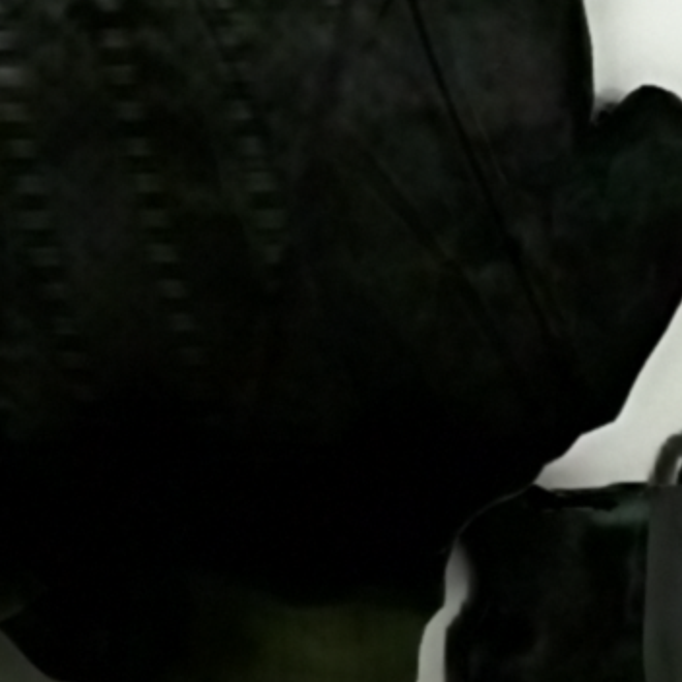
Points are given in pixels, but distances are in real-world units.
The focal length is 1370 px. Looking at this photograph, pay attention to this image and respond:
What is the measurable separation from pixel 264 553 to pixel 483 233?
6.2cm

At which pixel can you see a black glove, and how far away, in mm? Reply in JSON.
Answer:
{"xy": [157, 283], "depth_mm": 214}

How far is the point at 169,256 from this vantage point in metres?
0.21

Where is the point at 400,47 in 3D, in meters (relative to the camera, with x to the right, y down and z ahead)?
(0.009, -0.044, 0.211)

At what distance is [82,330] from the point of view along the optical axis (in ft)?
0.70

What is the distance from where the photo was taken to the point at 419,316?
21.4 centimetres

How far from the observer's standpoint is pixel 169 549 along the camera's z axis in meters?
0.22

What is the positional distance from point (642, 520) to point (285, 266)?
0.08 m

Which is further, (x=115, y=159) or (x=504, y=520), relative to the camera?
(x=504, y=520)

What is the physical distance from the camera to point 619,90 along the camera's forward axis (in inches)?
9.12

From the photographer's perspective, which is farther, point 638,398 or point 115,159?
point 638,398

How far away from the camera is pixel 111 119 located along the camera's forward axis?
21.3 cm

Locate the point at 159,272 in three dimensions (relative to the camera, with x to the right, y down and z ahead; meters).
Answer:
(-0.028, -0.010, 0.214)

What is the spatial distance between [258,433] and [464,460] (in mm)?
33

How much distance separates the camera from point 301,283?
0.21 m

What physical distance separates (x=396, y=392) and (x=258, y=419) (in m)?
0.02

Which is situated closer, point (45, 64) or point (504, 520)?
point (45, 64)

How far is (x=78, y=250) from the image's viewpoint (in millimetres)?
213
